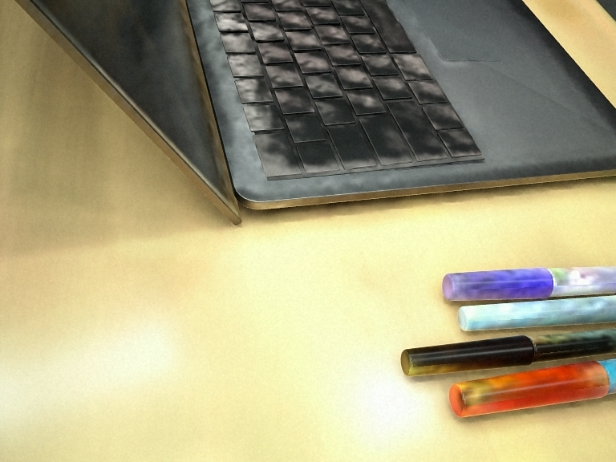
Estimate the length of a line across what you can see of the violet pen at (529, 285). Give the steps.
True size ≈ 1.2 cm
Edges: (528, 267), (530, 299)
Size in the image = sqrt((530 - 528)^2 + (299 - 267)^2) = 32 px
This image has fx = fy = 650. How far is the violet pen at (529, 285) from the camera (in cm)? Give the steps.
Depth = focal length * true size / size in the image = 650 * 1.2 / 32 = 24.4 cm
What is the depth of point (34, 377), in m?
0.210
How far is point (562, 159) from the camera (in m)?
0.309
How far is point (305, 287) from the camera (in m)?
0.249
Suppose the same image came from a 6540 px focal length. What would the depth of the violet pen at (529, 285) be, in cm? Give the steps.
Depth = focal length * true size / size in the image = 6540 * 1.2 / 32 = 245.2 cm
